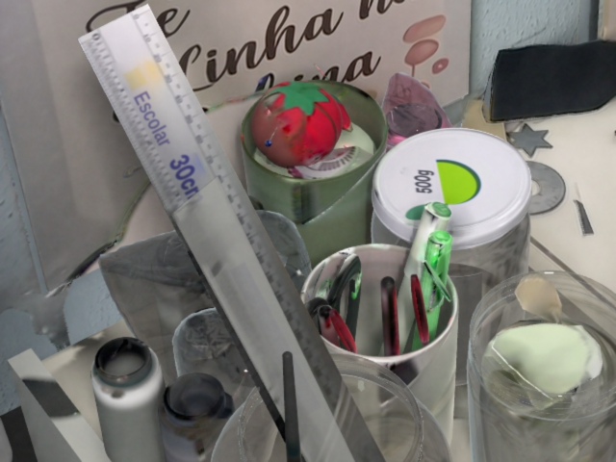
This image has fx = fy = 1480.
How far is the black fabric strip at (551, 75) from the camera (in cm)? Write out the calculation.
Real size ≈ 4.7 cm
Endpoints: (549, 44), (554, 115)
Apparent size = sqrt((554 - 549)^2 + (115 - 44)^2) = 71 px
Distance = focal length * real size / apparent size = 1480 * 4.7 / 71 = 98.0 cm
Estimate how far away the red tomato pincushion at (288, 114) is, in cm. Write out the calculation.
Real size ≈ 4.8 cm
Endpoints: (264, 92), (329, 154)
Apparent size = sqrt((329 - 264)^2 + (154 - 92)^2) = 90 px
Distance = focal length * real size / apparent size = 1480 * 4.8 / 90 = 78.9 cm
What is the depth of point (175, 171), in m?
0.651
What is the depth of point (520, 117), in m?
0.972
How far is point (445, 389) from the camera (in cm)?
74.8
